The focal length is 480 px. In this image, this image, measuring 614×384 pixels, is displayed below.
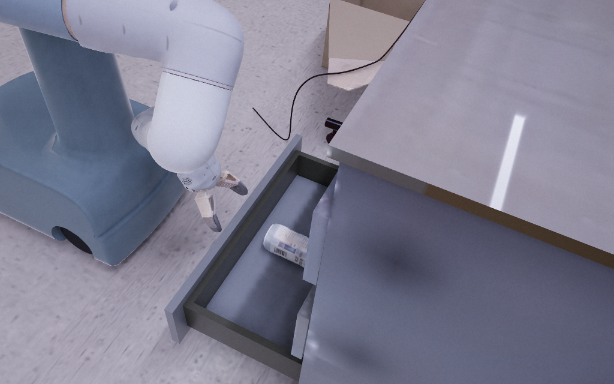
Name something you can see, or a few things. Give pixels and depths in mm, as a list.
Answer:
- plastic bottle (277, 233): 1114 mm

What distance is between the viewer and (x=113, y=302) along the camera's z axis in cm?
122.5

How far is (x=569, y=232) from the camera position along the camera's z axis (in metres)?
0.380

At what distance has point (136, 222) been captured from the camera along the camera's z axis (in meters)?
1.237

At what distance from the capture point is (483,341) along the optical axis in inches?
20.87

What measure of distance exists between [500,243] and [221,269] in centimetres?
73.4

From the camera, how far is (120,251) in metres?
1.230

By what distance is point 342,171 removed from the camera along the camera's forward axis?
17.48 inches

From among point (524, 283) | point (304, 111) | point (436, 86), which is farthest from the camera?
point (304, 111)

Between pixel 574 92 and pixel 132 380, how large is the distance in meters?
1.060

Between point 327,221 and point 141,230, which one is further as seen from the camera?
point 141,230

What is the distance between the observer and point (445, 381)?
2.063ft

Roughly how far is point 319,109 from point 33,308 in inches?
44.21

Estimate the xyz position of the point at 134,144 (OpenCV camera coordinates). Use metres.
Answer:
(-0.424, -0.117, 1.174)

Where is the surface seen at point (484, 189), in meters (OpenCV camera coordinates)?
(0.149, -0.002, 0.403)

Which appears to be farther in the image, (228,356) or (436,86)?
(228,356)

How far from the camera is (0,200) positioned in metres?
1.247

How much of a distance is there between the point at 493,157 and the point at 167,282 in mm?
1040
